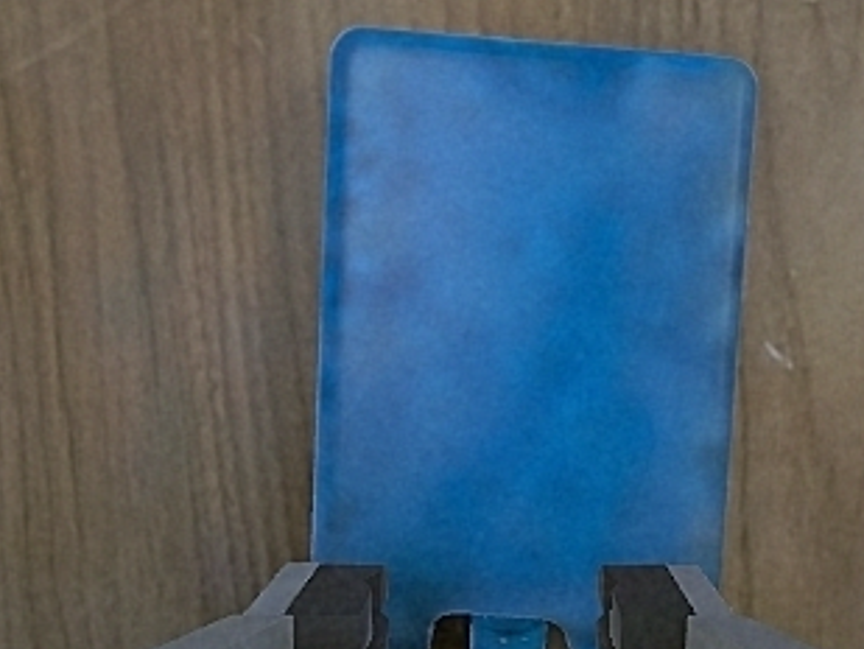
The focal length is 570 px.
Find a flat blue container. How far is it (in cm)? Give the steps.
Position in the image: (504, 465)
Edges: (502, 615), (546, 42)
Size in the image = sqrt((546 - 502)**2 + (615 - 42)**2) = 575 px
Physical size ~ 11.8 cm
Distance = focal length * physical size / size in the image = 570 * 11.8 / 575 = 11.7 cm
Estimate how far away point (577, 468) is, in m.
0.119
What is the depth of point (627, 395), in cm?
11.7
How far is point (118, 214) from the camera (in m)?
0.134
